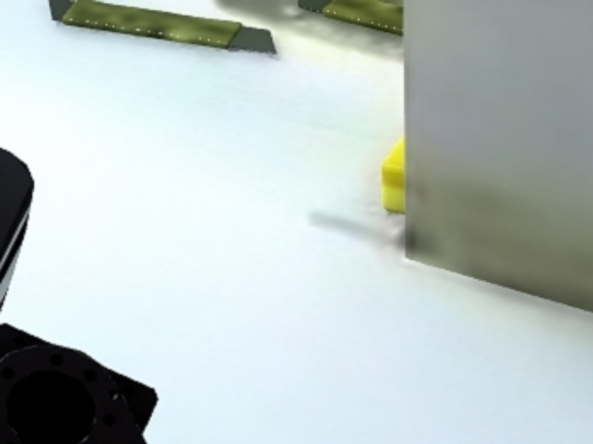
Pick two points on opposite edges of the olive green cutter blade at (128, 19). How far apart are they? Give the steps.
True size ≈ 9.4 cm
Endpoints: (49, 8), (272, 41)
Size in pixels = √((272 - 49)² + (41 - 8)²) = 225 px
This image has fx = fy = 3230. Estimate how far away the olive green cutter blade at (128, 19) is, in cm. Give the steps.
Depth = focal length × true size / size in pixels = 3230 × 9.4 / 225 = 134.9 cm
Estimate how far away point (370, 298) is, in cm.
113.1
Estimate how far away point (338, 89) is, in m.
1.254
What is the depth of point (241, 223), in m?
1.171
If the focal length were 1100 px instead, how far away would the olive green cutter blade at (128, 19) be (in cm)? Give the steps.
Depth = focal length × true size / size in pixels = 1100 × 9.4 / 225 = 46.0 cm
